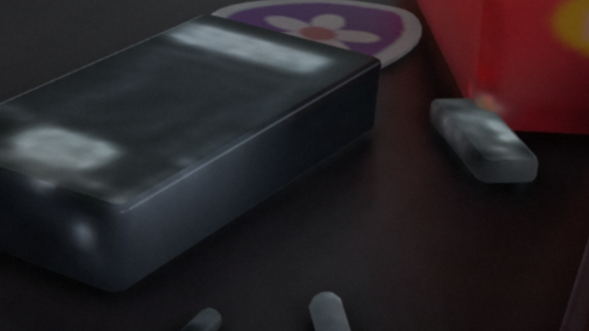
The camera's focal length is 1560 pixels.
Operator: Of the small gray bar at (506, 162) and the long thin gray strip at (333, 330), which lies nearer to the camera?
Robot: The long thin gray strip.
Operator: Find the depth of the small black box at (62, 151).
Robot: 30.9 cm.
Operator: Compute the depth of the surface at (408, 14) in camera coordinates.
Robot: 46.0 cm.
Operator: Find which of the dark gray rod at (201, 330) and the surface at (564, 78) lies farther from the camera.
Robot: The surface at (564, 78).
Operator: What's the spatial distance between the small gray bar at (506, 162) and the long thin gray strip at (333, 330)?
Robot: 9.2 cm.
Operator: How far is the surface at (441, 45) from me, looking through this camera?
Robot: 43.0 cm.
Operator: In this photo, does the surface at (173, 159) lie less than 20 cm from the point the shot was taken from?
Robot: No.
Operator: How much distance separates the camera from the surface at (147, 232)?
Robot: 29.7 cm.
